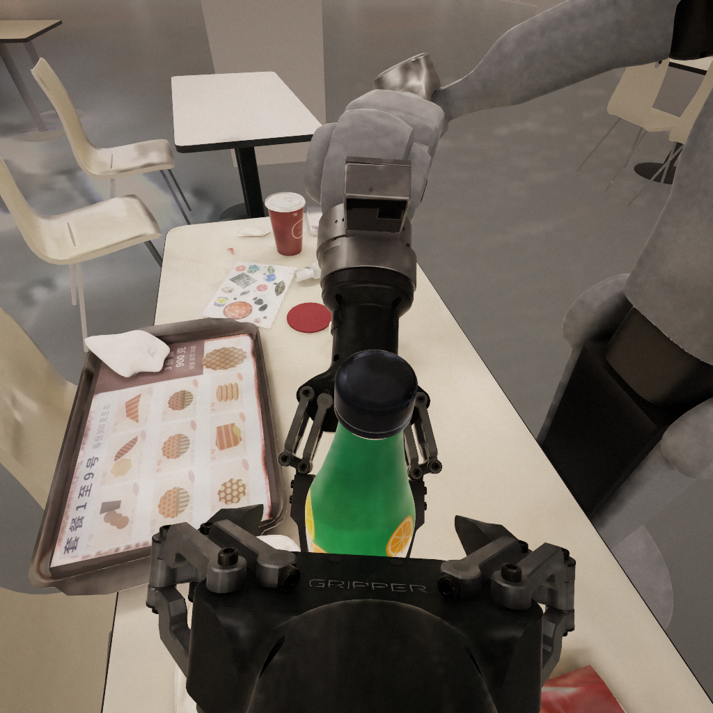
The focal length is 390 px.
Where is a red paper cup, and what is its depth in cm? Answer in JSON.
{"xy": [286, 230], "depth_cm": 88.9}
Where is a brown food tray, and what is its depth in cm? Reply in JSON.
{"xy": [61, 577], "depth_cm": 44.9}
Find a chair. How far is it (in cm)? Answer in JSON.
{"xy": [106, 234], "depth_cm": 160.2}
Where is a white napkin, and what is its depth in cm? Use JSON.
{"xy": [145, 345], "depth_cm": 66.8}
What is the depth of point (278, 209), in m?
0.847
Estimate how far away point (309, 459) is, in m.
0.260
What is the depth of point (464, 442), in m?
0.599
